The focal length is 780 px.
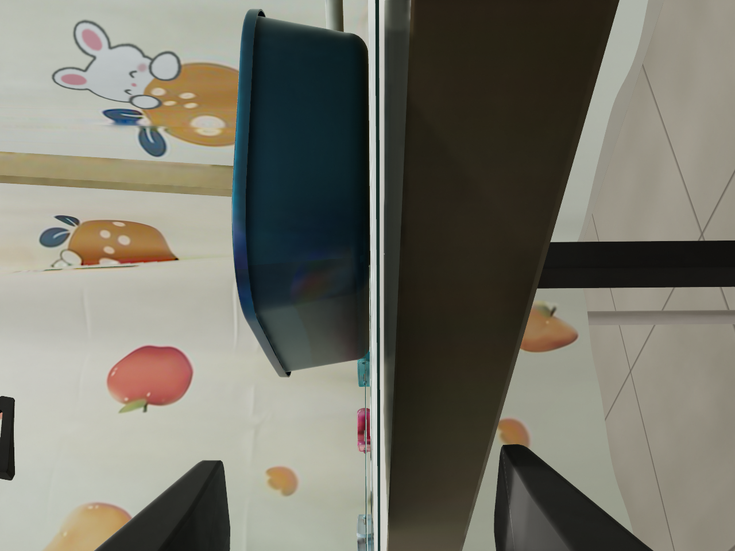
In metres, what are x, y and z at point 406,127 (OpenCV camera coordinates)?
(0.004, -0.015, 0.077)

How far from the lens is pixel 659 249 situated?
897 mm

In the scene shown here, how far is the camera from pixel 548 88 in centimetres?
7.3

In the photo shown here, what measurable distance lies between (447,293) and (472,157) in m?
0.024

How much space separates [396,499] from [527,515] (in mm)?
78

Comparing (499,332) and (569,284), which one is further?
(569,284)

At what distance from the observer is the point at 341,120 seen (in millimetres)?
373

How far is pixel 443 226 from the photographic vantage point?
3.51 inches

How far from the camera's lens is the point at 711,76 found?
166.8 centimetres

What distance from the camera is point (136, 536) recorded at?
2.96 inches

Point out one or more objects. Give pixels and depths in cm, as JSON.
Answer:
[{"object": "wooden clothesline stand", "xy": [150, 175], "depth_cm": 69.2}]

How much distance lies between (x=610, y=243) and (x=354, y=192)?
613mm

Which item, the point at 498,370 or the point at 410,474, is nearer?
the point at 498,370

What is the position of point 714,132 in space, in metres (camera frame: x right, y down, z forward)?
(0.741, -0.306, 1.656)

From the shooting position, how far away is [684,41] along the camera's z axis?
5.929 ft

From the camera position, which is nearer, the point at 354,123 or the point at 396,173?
the point at 396,173

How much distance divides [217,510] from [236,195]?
265 mm

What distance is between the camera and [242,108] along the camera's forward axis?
362mm
